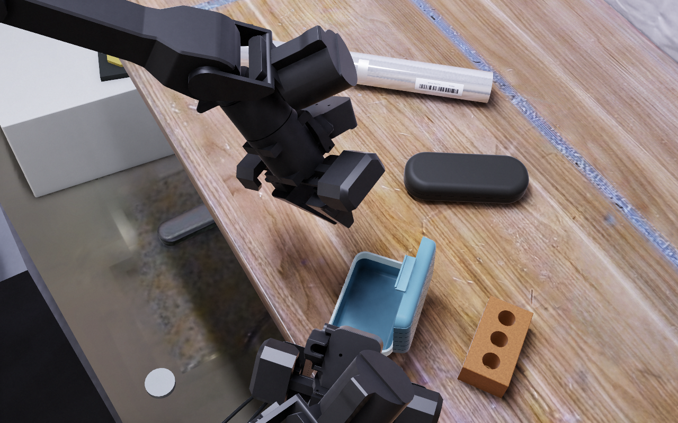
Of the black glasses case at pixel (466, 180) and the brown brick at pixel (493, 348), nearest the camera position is the brown brick.
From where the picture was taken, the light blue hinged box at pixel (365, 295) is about 89.1 cm away.
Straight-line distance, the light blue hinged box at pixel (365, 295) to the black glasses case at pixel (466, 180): 20.3 cm.
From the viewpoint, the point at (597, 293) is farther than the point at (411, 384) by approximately 28.5 cm.
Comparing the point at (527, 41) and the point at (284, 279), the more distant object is the point at (527, 41).
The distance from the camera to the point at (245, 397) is 171.3 cm.
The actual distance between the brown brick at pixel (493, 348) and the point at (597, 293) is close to 17.5 cm.
